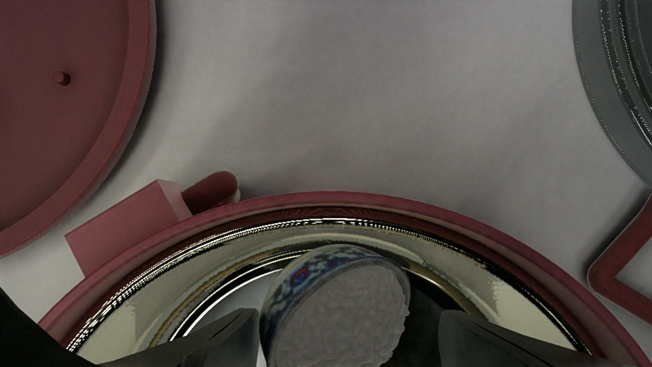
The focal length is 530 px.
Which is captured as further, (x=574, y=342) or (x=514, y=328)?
(x=514, y=328)

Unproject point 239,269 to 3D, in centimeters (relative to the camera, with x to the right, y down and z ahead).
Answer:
(-2.6, 2.6, 15.8)

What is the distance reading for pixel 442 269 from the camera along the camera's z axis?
0.15 m

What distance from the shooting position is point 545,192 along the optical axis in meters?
0.17

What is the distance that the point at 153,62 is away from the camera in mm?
156

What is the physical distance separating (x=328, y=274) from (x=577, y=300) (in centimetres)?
5.2

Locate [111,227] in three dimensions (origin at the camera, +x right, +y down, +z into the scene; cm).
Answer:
(-4.1, 0.8, 10.1)

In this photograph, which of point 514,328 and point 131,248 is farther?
point 514,328

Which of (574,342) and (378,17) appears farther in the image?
(378,17)

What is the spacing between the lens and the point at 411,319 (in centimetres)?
15.9

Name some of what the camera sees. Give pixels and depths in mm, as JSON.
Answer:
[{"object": "small rice bowl", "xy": [353, 303], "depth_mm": 123}]

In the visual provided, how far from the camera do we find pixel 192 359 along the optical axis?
8.3cm

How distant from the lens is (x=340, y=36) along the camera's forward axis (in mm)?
168

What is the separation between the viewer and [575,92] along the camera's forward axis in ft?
0.55

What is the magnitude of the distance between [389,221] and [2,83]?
5.18 inches

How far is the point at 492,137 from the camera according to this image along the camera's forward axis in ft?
0.55

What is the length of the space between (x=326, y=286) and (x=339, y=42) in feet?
0.27

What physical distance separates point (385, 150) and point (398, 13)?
0.04 meters
